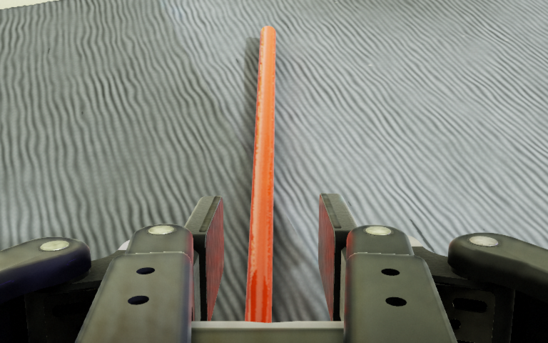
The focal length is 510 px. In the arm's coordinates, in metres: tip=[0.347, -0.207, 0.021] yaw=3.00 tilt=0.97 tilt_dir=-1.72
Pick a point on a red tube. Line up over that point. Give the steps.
Red tube: at (265, 118)
Going straight down, the gripper lands at: (270, 250)
Offset right in the picture ≈ -0.002 m
Offset up in the picture ≈ 0.059 m
Picture right, in the arm's axes = (cos(yaw), sin(yaw)) = (cos(3.00), sin(3.00)) = (-0.990, 0.141)
Picture up, in the arm's axes = (-sin(yaw), cos(yaw)) = (-0.141, -0.990)
Move = offset right · picture right + offset up · picture up = -0.002 · (-0.990, 0.141) + 0.059 · (-0.141, -0.990) = (-0.006, -0.059) m
Goal = tip + move = (0.347, -0.207) + (-0.006, -0.059) = (0.341, -0.266) m
Distance to move = √((-0.006)² + (-0.059)²) = 0.059 m
Lined up to begin with (within 0.02 m)? 0.059 ≥ 0.02, so no
